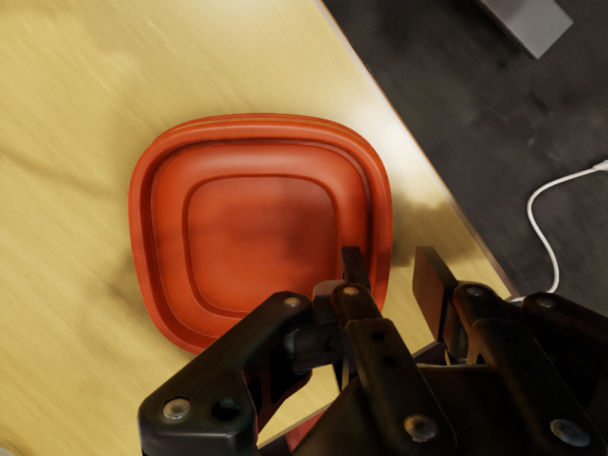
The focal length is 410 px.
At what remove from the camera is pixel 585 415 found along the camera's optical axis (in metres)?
0.075

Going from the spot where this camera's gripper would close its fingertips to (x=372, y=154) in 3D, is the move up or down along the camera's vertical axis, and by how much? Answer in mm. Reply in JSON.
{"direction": "up", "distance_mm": 45}

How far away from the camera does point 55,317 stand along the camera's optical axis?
0.204 m

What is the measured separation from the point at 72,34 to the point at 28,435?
0.212 meters

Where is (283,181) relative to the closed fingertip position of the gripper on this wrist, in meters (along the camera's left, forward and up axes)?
(0.042, 0.001, 0.036)

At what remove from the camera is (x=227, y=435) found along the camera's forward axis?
7.6 centimetres

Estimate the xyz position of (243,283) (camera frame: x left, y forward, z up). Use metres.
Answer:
(0.028, 0.189, -0.026)

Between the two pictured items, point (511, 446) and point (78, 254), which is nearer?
point (511, 446)

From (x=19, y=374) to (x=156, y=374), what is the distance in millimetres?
72

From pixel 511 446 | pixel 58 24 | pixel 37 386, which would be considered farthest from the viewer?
pixel 37 386

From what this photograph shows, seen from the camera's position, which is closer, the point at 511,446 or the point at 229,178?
the point at 511,446

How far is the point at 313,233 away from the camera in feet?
0.591

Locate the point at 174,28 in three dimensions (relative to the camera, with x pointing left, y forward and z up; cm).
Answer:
(5.0, 16.0, 7.7)

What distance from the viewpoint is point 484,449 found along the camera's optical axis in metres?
0.075

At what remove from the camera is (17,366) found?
214 mm

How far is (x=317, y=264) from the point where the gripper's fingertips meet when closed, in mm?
31

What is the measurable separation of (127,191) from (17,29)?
0.239 feet

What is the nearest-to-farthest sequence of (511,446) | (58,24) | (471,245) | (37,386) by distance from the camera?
(511,446) → (58,24) → (471,245) → (37,386)

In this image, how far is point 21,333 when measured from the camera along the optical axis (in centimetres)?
20.7

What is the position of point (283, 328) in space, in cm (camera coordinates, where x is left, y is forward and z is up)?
(0.6, 11.1, -2.7)

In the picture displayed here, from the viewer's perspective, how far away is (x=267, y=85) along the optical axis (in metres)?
0.167

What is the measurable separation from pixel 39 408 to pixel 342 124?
219mm

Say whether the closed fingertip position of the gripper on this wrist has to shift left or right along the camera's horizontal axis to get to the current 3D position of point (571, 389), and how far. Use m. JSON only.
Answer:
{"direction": "right", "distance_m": 0.043}

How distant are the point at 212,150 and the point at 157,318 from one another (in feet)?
0.264

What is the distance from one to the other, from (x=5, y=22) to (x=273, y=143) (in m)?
0.113

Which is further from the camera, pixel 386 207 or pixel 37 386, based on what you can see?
pixel 37 386

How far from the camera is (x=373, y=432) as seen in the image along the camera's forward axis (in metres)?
0.079
